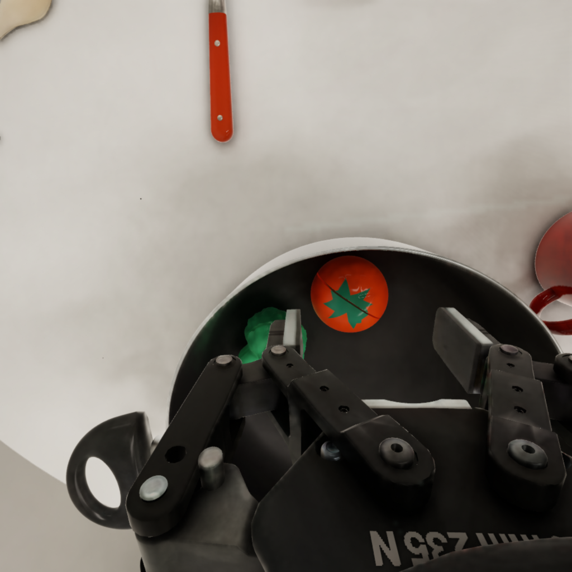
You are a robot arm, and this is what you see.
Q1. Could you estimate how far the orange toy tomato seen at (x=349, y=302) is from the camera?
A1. It's roughly 0.244 meters from the lens.

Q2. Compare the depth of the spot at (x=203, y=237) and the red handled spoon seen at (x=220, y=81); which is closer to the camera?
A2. That would be the red handled spoon seen at (x=220, y=81).

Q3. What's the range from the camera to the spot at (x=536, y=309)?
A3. 0.258 meters from the camera.

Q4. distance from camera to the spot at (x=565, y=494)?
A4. 0.069 meters, roughly.

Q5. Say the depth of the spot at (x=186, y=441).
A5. 0.082 meters, roughly.

